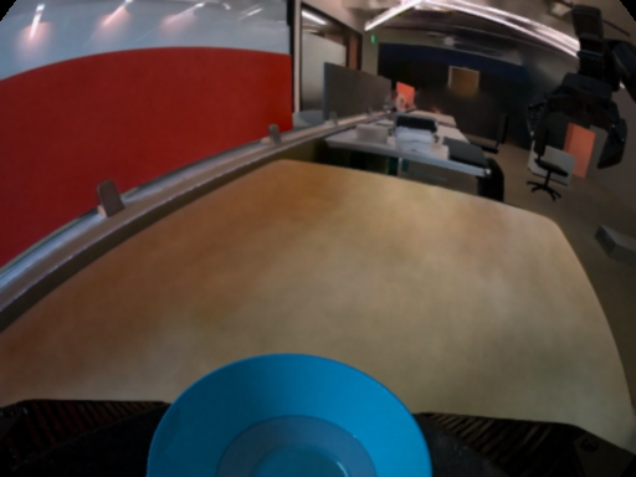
### Which of the point at column 547, row 109 and the point at column 76, row 405 is the camera farther from?
a) the point at column 547, row 109
b) the point at column 76, row 405
a

### How far is it from the point at column 547, row 109 over to the point at column 518, row 436?
a) 56.5 in
b) 15.9 in
c) 106.2 in
d) 30.0 in
b

### Compare the depth of the point at column 600, row 164 and the point at column 425, row 424; which is closer to the camera?
a) the point at column 425, row 424
b) the point at column 600, row 164
a

### What depth would a depth sensor at the camera report for the point at column 534, row 136?
a) 9.5 in
b) 5.2 in
c) 17.5 in
d) 32.1 in
a

### Distance of the point at column 518, row 436 from the lens?
a) 0.4 in
b) 0.7 in
c) 1.4 in
c

### What's the depth to the point at column 554, row 95?
a) 18.8 in
b) 4.2 in
c) 2.0 in
d) 8.9 in
d

